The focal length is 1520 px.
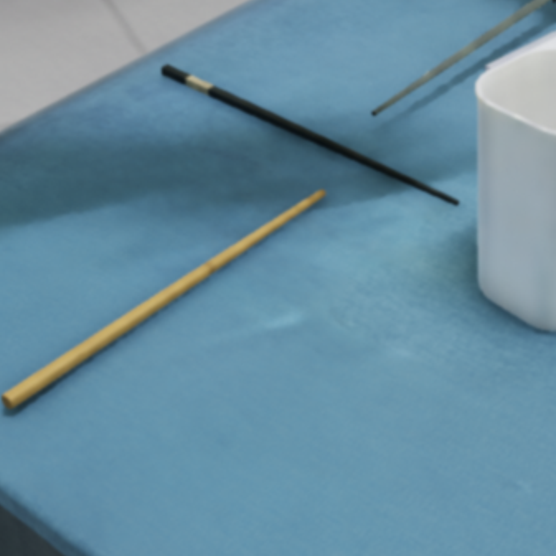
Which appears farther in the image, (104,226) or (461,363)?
(104,226)

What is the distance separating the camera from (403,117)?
96.5 cm

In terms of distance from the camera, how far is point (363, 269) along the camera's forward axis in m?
0.838

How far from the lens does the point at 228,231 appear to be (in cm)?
86.9

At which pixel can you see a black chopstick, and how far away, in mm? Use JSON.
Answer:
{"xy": [236, 104], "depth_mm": 974}

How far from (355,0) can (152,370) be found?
1.387 ft

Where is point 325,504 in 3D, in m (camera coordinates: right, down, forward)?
(0.022, 0.103, 0.699)

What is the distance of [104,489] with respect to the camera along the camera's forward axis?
2.340 feet

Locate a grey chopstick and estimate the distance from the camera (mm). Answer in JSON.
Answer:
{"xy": [423, 80], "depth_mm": 959}

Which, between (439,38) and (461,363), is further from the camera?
(439,38)

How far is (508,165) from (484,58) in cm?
29.4

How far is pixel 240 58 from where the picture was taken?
1030mm

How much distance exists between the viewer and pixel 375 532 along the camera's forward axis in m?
0.685

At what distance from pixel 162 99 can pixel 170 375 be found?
273 millimetres

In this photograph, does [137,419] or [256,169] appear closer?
[137,419]

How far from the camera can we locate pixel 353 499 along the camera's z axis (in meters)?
0.701

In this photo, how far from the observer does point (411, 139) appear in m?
0.945

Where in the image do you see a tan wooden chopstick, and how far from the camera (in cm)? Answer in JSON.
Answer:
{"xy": [17, 398], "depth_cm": 74.9}

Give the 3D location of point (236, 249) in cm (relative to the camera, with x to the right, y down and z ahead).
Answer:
(-2.3, -1.6, 84.5)

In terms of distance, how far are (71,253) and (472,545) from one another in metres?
0.300
